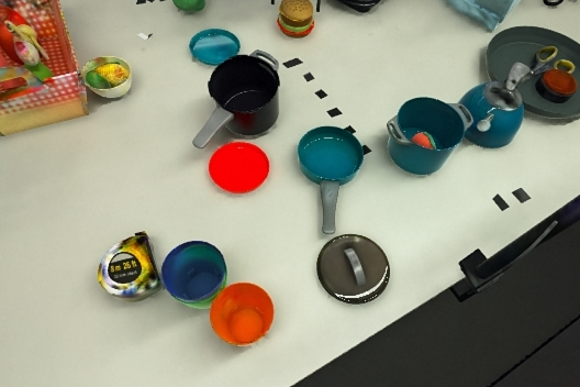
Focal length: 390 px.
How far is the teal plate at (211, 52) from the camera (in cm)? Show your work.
Physical size ≈ 9.6 cm
Edges: (194, 57), (233, 34)
Size in pixels = sqrt((233 - 194)^2 + (57 - 34)^2) = 45 px
Distance = focal length * physical size / size in pixels = 390 * 9.6 / 45 = 83.2 cm
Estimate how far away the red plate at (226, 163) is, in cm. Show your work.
Physical size ≈ 10.0 cm
Edges: (208, 167), (268, 167)
Size in pixels = 268 - 208 = 60 px
Distance = focal length * physical size / size in pixels = 390 * 10.0 / 60 = 65.0 cm
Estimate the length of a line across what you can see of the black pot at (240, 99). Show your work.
Physical size ≈ 11.7 cm
Edges: (209, 94), (278, 112)
Size in pixels = sqrt((278 - 209)^2 + (112 - 94)^2) = 71 px
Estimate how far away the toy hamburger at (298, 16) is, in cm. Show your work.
Physical size ≈ 7.7 cm
Edges: (277, 16), (314, 16)
Size in pixels = 314 - 277 = 37 px
Distance = focal length * physical size / size in pixels = 390 * 7.7 / 37 = 81.2 cm
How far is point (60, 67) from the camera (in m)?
0.72
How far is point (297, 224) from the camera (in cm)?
62.4
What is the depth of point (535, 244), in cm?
46.7
